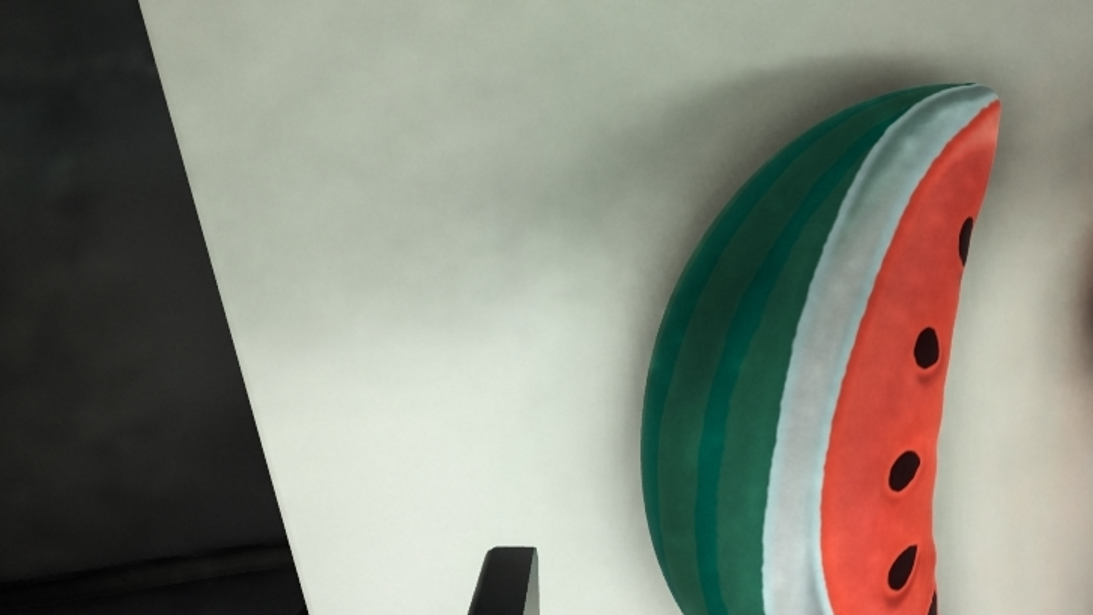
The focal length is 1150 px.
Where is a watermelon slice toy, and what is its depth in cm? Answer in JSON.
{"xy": [838, 305], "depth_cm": 18.8}
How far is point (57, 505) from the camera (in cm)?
105.5
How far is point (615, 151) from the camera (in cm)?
22.6
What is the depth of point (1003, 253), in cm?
23.2
